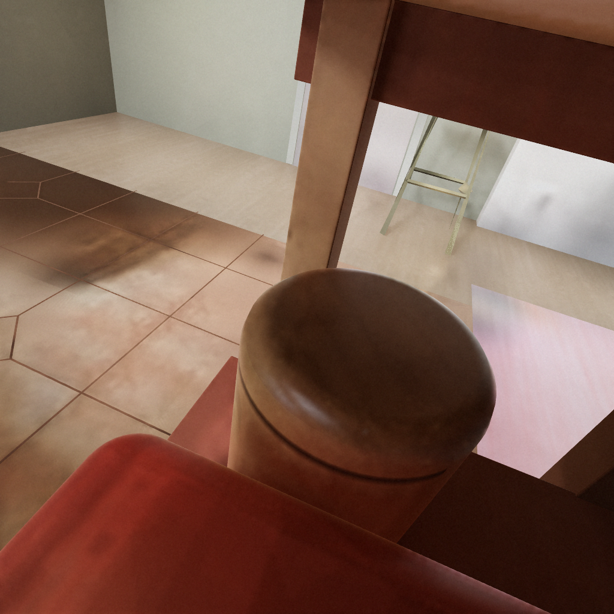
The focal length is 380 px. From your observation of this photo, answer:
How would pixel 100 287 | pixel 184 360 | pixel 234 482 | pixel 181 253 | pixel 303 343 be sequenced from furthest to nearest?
1. pixel 181 253
2. pixel 100 287
3. pixel 184 360
4. pixel 303 343
5. pixel 234 482

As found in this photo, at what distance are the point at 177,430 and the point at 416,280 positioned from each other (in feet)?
4.92

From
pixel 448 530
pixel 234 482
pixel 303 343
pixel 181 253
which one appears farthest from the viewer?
pixel 181 253

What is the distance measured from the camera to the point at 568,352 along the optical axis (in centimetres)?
148.8

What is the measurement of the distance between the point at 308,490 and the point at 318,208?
21.9 centimetres

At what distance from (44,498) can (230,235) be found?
1215mm

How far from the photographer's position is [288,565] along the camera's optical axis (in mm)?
165

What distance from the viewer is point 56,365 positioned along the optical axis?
1005 millimetres

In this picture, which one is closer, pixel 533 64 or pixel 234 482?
pixel 234 482

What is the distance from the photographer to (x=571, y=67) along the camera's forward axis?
0.756 feet

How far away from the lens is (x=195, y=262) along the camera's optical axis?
59.23 inches

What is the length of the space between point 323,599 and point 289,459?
0.07m

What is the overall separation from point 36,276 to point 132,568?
4.627 ft

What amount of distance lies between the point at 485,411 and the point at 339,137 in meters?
0.22

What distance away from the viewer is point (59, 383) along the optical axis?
0.96 meters

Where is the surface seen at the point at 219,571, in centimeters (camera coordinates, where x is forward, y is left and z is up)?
(15.9, 3.7, -11.2)

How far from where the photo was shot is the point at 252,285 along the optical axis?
1454 millimetres

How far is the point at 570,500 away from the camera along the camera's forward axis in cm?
39.9

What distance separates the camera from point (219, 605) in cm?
15.0

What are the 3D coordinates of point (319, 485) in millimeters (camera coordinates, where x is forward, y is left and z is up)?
(206, -7, -99)

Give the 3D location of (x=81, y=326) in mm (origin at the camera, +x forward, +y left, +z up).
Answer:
(1130, 678, -59)

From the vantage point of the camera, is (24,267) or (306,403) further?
(24,267)

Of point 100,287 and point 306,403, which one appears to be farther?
point 100,287
